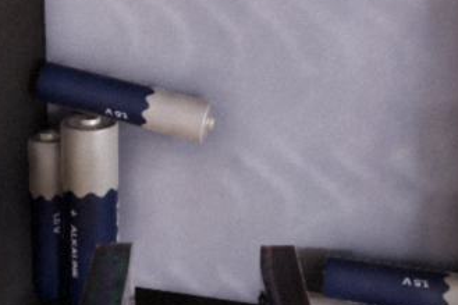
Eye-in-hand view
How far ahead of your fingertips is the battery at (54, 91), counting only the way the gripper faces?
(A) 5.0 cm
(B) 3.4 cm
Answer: (A) 5.0 cm
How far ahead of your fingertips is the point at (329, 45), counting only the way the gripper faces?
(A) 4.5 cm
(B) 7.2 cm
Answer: (A) 4.5 cm
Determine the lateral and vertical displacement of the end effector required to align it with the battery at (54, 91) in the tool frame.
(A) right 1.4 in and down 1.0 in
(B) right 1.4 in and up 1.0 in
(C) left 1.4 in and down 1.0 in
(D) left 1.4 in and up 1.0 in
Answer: (D) left 1.4 in and up 1.0 in
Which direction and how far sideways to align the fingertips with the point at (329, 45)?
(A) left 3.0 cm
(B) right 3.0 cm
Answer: (B) right 3.0 cm
